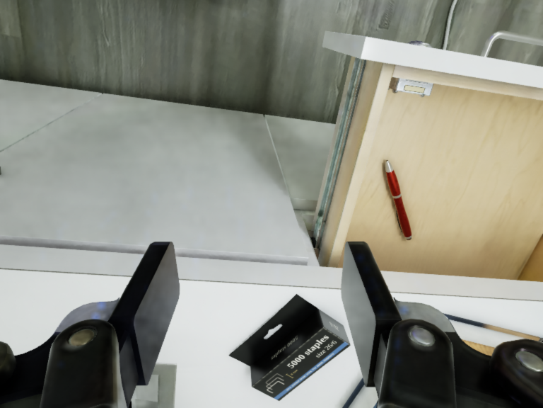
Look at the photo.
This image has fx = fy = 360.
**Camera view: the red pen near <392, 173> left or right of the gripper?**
Right

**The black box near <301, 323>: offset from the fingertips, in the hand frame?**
37 mm to the right / 211 mm down / 200 mm forward

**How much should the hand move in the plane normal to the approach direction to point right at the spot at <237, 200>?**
45 mm to the left / 144 mm down

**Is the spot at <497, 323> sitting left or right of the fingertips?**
Right

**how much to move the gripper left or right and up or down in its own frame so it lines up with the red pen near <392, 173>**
166 mm to the right / 95 mm down

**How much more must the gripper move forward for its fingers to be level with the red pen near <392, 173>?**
355 mm

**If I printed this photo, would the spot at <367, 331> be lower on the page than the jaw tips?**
Yes

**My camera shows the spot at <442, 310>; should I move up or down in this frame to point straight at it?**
Down

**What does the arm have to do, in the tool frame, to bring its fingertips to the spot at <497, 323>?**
269 mm to the right / 235 mm down / 226 mm forward

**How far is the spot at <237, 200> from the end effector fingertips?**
405 mm

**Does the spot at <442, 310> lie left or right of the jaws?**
Right

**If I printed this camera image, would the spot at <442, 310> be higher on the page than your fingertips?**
No

